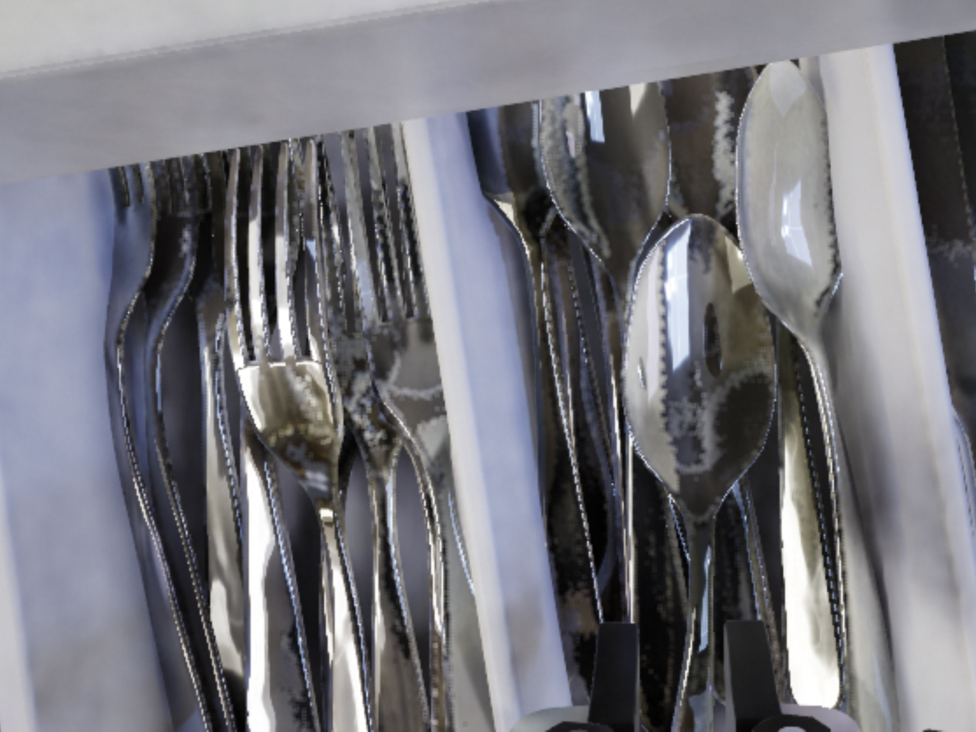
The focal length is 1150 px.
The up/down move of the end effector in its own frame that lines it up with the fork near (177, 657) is 21mm down.
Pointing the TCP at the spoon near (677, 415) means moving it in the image up.
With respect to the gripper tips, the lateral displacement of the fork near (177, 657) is 113mm left.
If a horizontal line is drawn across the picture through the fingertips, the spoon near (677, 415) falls above it.
